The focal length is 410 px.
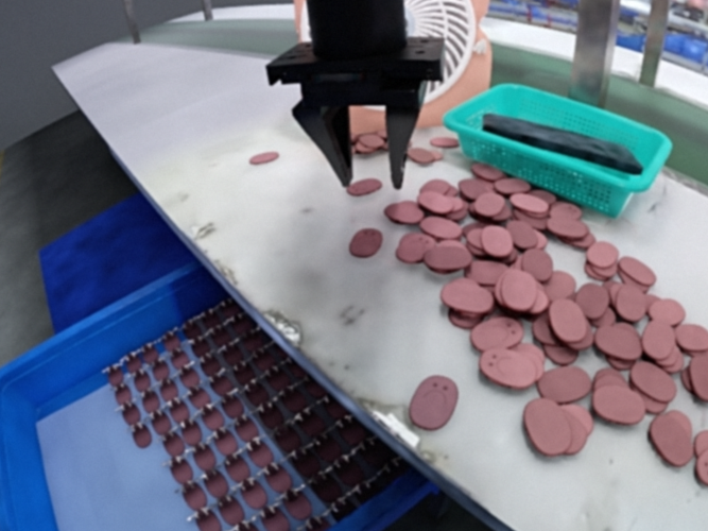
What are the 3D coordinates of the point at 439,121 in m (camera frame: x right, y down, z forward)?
(0.103, -0.173, 0.465)

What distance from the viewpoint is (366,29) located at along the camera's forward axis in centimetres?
19.0

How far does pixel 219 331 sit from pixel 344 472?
0.262 metres

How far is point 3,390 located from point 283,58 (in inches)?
22.14

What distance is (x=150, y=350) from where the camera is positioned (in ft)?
1.719

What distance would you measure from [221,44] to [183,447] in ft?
3.767

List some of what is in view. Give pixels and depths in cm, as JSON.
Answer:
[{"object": "pale liner", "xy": [86, 491], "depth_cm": 36.9}, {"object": "blue plastic tray", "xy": [59, 372], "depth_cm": 45.9}]

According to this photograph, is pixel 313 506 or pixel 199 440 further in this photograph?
pixel 199 440

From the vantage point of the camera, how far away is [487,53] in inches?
16.86

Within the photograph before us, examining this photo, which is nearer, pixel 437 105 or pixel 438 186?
pixel 438 186

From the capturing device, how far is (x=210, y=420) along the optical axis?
44.3 cm

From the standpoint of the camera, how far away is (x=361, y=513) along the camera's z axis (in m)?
0.289

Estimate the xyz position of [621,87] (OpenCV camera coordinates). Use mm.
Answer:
(493, -325, 593)

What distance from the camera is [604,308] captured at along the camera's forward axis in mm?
236

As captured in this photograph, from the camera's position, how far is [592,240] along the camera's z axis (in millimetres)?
290

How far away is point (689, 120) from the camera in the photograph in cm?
48.7

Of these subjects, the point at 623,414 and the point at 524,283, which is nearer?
the point at 623,414

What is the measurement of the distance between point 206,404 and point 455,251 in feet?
1.166
